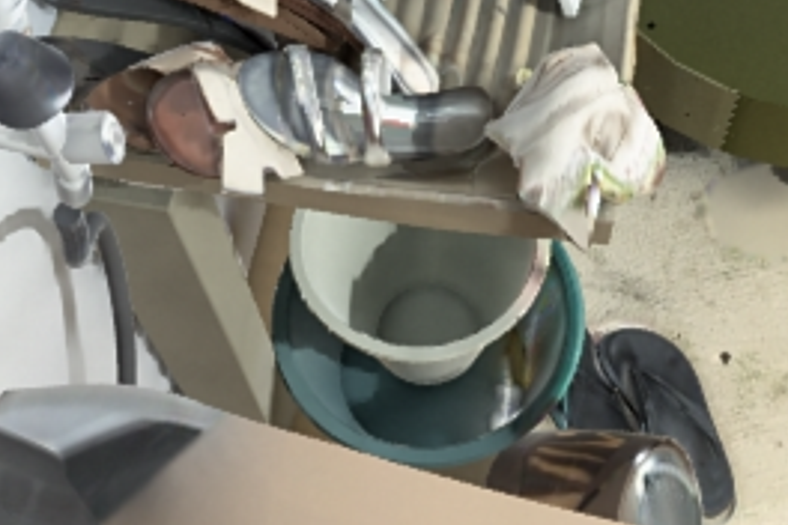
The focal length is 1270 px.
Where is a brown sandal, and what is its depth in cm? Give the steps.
Pixel: (192, 111)
Opposite edges: (179, 68), (255, 196)
Span in pixels = √((255 − 179)² + (196 − 68)²) = 149 px
Actual span ≈ 12.0 cm
Depth = focal length × actual span ÷ span in pixels = 1270 × 12.0 ÷ 149 = 102.3 cm
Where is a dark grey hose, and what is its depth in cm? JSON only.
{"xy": [76, 252], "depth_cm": 86.0}
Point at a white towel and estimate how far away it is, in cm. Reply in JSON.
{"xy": [571, 108], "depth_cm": 102.4}
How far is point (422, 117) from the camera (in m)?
1.110
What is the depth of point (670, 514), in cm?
161.8
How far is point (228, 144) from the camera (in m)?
1.020
